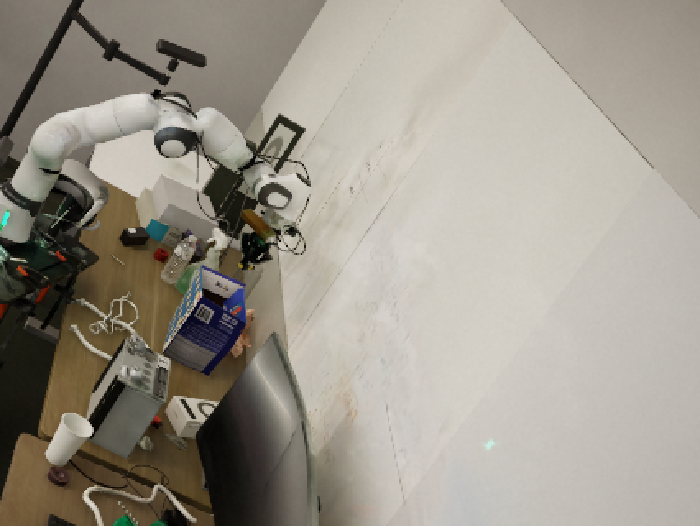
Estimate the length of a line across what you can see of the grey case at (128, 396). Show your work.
Physical size ~ 30.3 cm
Edge pixels: (98, 445), (156, 351)
Apparent size = sqrt((156 - 98)**2 + (445 - 351)**2) = 110 px
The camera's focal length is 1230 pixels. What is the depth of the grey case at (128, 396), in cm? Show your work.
Distance from the camera = focal length * physical size / apparent size = 1230 * 30.3 / 110 = 338.8 cm
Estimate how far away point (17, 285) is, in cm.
348.5
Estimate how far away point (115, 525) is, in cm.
293.3
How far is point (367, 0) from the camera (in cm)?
512.4
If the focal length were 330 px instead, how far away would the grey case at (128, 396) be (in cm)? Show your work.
Distance from the camera = focal length * physical size / apparent size = 330 * 30.3 / 110 = 90.9 cm
